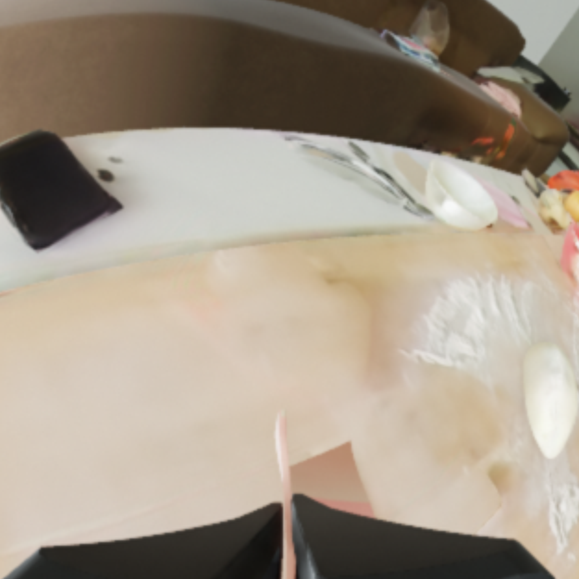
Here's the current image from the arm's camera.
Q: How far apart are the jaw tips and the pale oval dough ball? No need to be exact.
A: About 10 inches.
